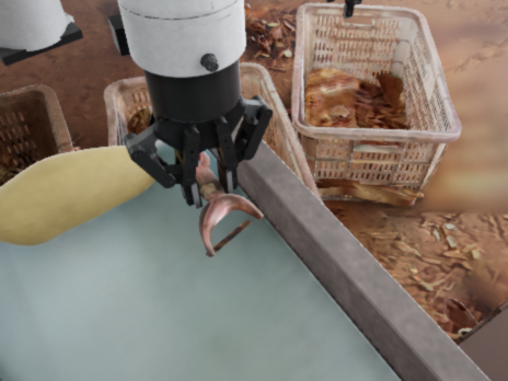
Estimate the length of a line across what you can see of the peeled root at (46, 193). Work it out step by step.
Physical size ≈ 7.7 cm
Edges: (32, 164), (66, 231)
Apparent size = sqrt((66 - 32)^2 + (231 - 164)^2) = 75 px
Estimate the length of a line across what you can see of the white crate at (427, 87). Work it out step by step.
Physical size ≈ 36.5 cm
Edges: (292, 97), (453, 105)
Apparent size = sqrt((453 - 292)^2 + (105 - 97)^2) = 161 px
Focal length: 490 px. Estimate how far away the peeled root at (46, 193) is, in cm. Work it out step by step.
Distance from the camera = focal length * physical size / apparent size = 490 * 7.7 / 75 = 50.3 cm
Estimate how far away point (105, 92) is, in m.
1.069
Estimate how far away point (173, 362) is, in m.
0.451
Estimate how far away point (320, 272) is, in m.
0.510
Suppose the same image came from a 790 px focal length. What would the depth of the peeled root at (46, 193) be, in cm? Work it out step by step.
Distance from the camera = focal length * physical size / apparent size = 790 * 7.7 / 75 = 81.1 cm
